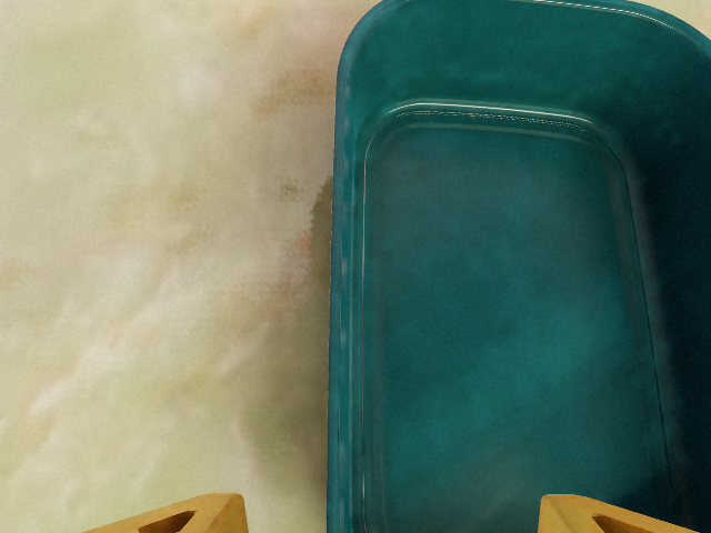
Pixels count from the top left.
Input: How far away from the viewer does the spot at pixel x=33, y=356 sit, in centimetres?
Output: ~24.0 centimetres.
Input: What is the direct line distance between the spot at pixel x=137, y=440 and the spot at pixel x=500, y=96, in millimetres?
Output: ~218 millimetres.
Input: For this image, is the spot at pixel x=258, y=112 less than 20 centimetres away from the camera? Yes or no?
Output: No.
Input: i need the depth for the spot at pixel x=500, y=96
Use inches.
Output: ~11.5 inches.
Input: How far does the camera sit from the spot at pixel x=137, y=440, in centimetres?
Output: ~23.5 centimetres.
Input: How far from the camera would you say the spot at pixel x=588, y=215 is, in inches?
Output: ~11.3 inches.
